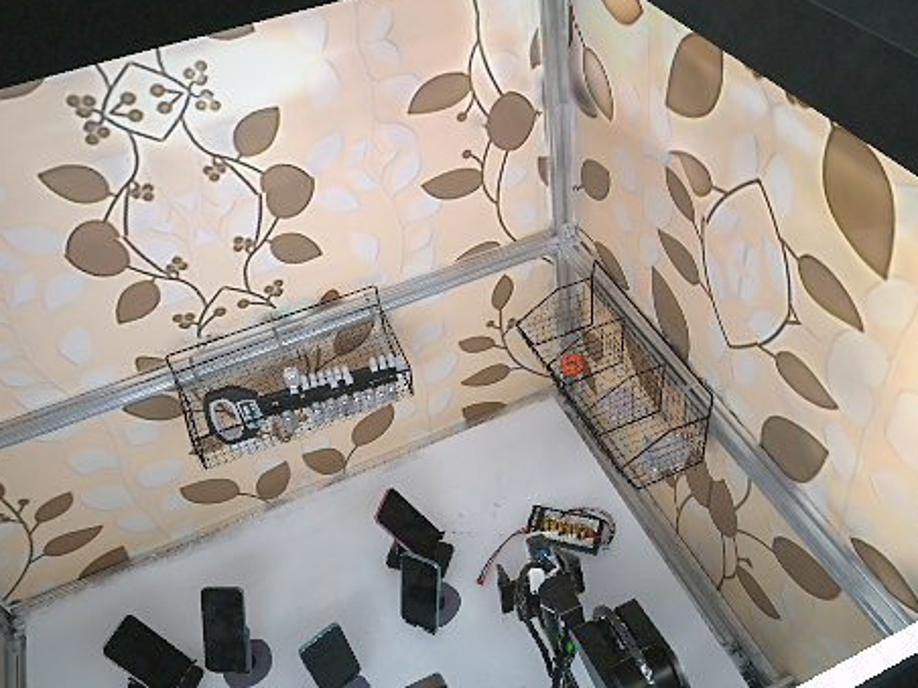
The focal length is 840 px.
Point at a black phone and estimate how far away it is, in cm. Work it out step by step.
Position in the image: (232, 648)
Endpoints: (224, 586), (224, 671)
Size in the image = 671 − 586 = 85 px
True size ≈ 14.6 cm
Distance from the camera = focal length × true size ÷ size in the image = 840 × 14.6 ÷ 85 = 144.3 cm
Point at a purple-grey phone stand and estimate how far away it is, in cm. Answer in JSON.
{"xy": [254, 674], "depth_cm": 141.0}
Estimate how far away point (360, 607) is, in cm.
148.3
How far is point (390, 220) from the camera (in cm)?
139.9
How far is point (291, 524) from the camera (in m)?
1.623
